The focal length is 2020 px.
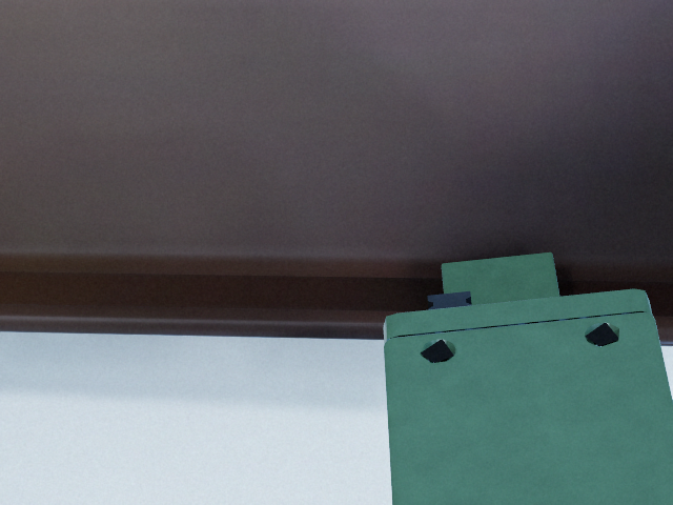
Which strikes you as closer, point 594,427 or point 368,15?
point 594,427

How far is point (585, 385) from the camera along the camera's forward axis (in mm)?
305

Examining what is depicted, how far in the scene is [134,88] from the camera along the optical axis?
466mm

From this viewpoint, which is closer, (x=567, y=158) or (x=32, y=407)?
(x=567, y=158)

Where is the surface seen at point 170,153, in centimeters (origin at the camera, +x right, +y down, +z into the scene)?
(-3.8, -2.3, 46.3)

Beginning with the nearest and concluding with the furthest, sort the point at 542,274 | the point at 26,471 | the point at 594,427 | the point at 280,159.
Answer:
1. the point at 594,427
2. the point at 542,274
3. the point at 280,159
4. the point at 26,471

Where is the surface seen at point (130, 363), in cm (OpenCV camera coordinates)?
(-5.2, 2.8, 50.9)

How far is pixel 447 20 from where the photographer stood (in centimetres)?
45.4

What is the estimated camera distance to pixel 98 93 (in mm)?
468

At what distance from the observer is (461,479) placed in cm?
29.3

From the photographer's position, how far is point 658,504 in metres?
0.284

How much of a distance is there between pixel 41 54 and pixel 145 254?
5.4 centimetres

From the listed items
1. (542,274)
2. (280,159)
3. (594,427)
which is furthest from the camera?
(280,159)

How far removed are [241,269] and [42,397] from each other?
0.265 ft

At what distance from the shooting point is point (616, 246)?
1.452 ft

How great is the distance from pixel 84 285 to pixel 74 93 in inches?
1.82

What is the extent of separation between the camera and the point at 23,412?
50.8cm

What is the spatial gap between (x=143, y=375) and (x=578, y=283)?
124mm

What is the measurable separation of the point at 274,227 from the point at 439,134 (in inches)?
1.68

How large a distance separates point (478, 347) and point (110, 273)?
0.541 ft

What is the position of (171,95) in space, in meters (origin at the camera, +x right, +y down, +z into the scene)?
(-0.038, -0.036, 0.464)

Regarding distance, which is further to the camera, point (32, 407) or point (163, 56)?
point (32, 407)

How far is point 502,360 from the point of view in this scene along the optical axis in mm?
311
